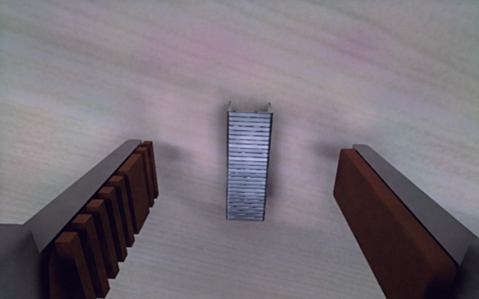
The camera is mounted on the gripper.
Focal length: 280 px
If the hand keeps moving straight where it points, how far until the fingertips are level with the point at 57,131? Answer in a sentence.
Answer:
The point at 57,131 lies ahead of the gripper tips, along the gripper axis, by 1.3cm.
Please say if the point at 57,131 is on the left or right of the tool. Answer in a sentence.
Answer:
The lateral correction needed for the point at 57,131 is to the left.
Move the jaws to point at the point at 165,122: how far each way? Answer in a sentence.
Answer:
In the plane normal to the approach direction, the tool must move to align with the point at 165,122 by 2.4cm to the left and 0.9cm up.
Please tell me how far I should go up or down in the tool frame to center on the point at 243,279. Answer in a sentence.
Answer:
In the gripper's frame, the point at 243,279 sits relative to its pointing line, up or down, at 5.5cm down.
Tell me the along-axis distance from the gripper's tips to the point at 165,122. Answer in a sentence.
Answer:
The along-axis distance from the fingertips to the point at 165,122 works out to 1.3cm.
tcp to the point at 243,279 along the approach axis, how far
Answer in a sentence.
Answer:
Measured along the approach axis, the fingertips are short of the point at 243,279 by 1.3cm.
